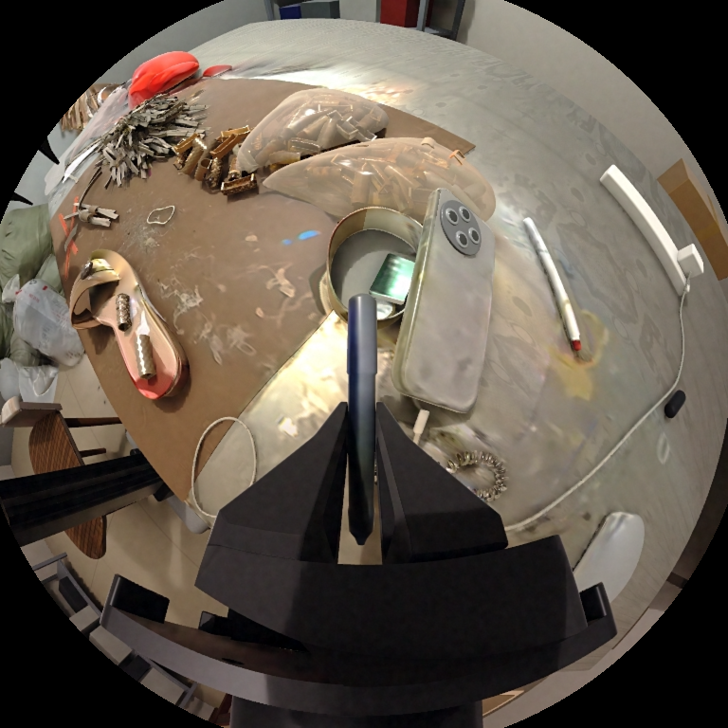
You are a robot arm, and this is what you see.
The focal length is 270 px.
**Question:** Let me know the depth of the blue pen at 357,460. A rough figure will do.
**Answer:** 11 centimetres.

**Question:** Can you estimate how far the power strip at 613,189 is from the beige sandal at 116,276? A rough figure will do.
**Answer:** 65 centimetres.

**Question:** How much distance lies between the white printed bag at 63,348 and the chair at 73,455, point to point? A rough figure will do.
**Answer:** 86 centimetres.

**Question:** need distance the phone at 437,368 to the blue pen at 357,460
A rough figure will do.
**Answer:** 8 centimetres.

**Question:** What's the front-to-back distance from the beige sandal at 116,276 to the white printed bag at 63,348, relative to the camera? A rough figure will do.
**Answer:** 59 centimetres.

